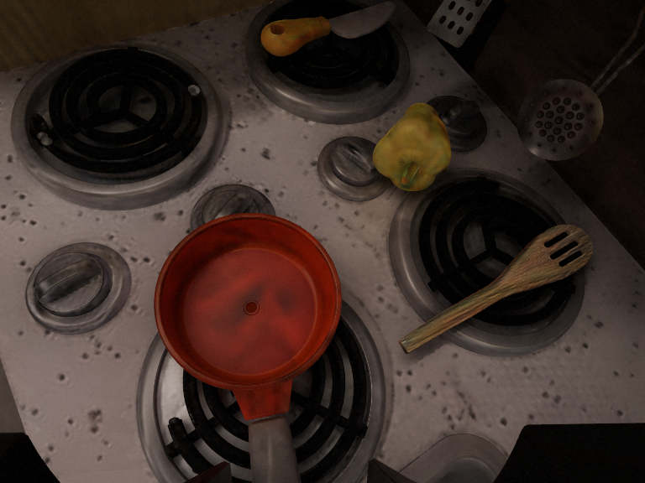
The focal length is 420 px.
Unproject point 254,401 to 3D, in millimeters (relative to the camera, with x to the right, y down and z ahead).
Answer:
(-30, 70, 183)

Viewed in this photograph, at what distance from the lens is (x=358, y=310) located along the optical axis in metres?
0.259

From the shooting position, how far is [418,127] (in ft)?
0.840

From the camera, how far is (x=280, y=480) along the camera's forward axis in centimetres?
16.4

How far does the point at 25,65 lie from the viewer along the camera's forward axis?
0.978 feet

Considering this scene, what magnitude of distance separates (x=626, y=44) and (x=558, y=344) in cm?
17.5

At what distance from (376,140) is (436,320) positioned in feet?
0.480

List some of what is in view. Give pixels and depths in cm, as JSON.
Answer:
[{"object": "stove knob", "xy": [62, 281], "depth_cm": 22.0}, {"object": "toy utensil", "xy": [347, 25], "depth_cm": 32.8}, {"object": "turner", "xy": [453, 39], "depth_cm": 28.2}, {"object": "yellow bell pepper", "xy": [422, 146], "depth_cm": 26.0}, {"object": "orange pot", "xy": [263, 306], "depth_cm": 22.9}, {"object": "wooden utensil", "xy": [539, 272], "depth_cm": 26.3}]

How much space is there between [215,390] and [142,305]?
0.227 feet

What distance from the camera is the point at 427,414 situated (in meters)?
0.239

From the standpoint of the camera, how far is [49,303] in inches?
8.78

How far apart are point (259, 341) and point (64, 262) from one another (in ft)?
0.389

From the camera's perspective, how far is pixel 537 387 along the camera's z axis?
10.06 inches

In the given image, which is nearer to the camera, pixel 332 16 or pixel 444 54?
pixel 332 16

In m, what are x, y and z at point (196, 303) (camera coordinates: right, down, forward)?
(-0.067, 0.033, 0.224)

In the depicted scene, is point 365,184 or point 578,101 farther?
point 365,184

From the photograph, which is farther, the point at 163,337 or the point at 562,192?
the point at 562,192

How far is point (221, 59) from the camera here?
0.328 meters
